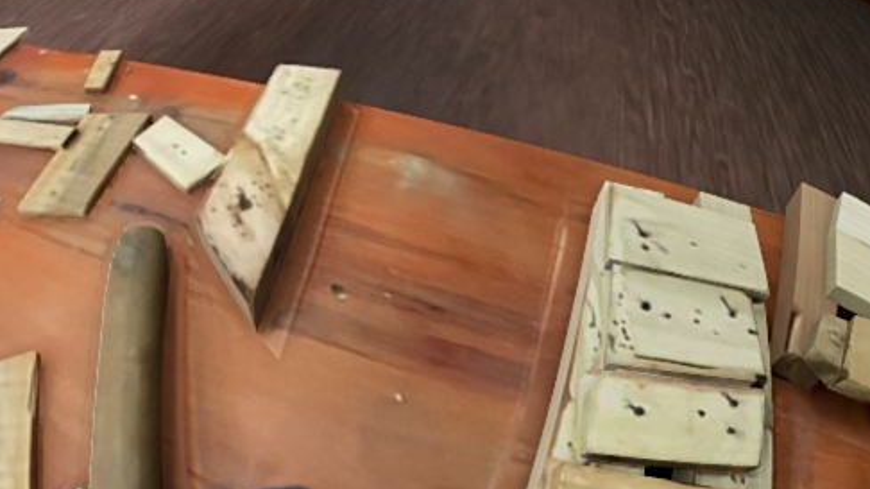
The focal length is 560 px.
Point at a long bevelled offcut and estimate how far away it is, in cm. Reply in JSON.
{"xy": [230, 226], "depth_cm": 29.6}
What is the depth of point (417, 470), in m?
0.234
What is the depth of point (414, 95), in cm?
168.7
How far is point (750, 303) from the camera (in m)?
0.251
